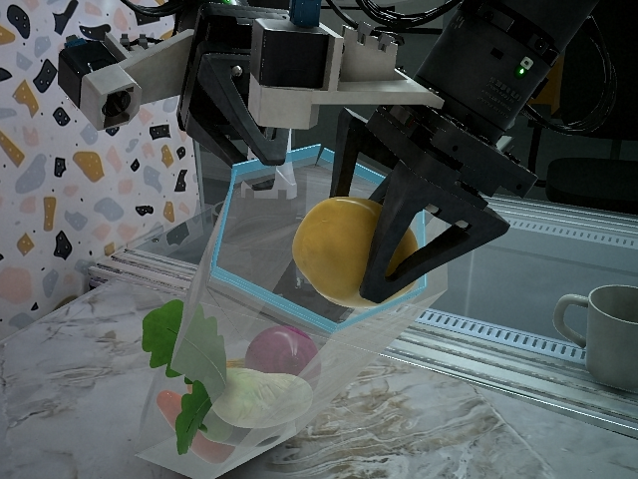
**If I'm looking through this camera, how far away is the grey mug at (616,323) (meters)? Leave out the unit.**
0.673

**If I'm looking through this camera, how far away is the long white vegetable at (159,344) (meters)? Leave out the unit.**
0.442

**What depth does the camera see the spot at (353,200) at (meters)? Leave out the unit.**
0.342

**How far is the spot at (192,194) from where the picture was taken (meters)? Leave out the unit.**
1.187

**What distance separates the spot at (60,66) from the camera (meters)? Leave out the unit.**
0.397

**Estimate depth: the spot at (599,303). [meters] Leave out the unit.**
0.739

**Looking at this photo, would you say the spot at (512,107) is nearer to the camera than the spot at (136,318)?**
Yes.

